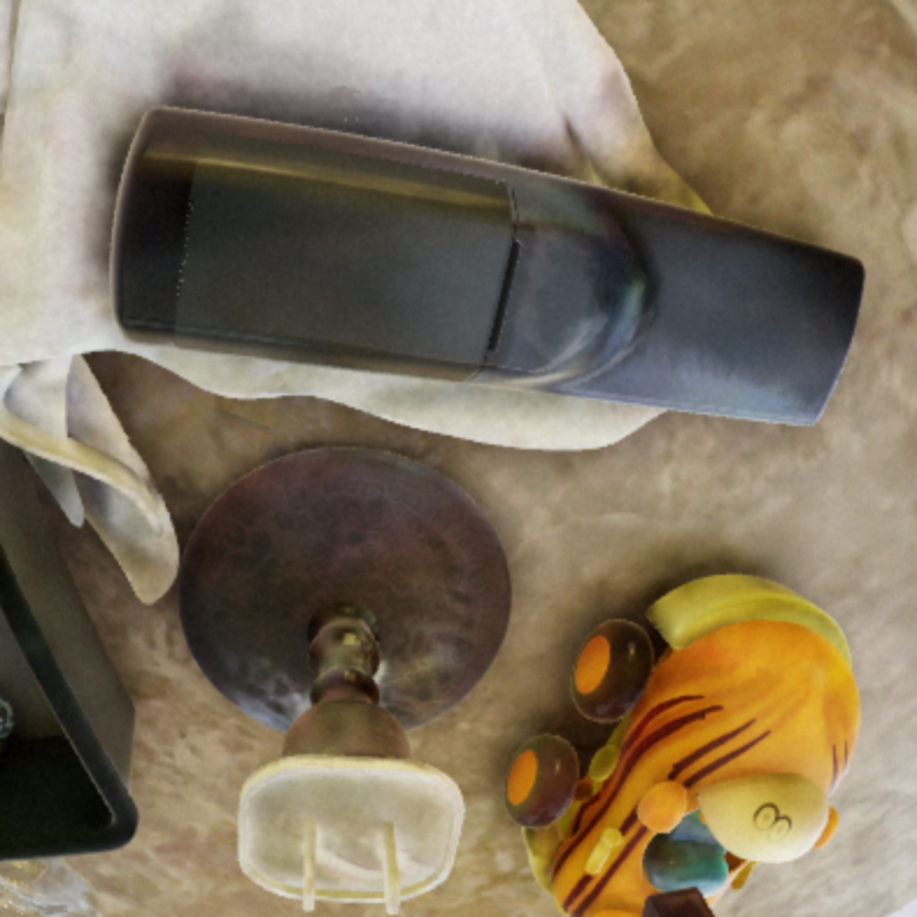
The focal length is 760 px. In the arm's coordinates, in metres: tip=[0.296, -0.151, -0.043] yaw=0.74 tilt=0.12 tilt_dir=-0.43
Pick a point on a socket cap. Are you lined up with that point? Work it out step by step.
Socket cap: at (410, 820)
Where the gripper would land: (312, 789)
Gap right in the picture ≈ 0.017 m
Gap up in the picture ≈ -0.008 m
Picture right, in the arm's axes = (cos(yaw), sin(yaw)) = (cos(0.74), sin(0.74)) = (0.738, 0.674)
Picture up, in the arm's axes = (-sin(yaw), cos(yaw)) = (-0.674, 0.738)
Move = gap right × picture right + gap up × picture up = 0.017 × (0.738, 0.674) + (-0.008) × (-0.674, 0.738) = (0.018, 0.006) m
New position = tip + move = (0.296, -0.151) + (0.018, 0.006) = (0.314, -0.145) m
Distance to move = √(0.018² + 0.006²) = 0.019 m
Lined up (within 0.02 m)? 0.019 < 0.02, so yes
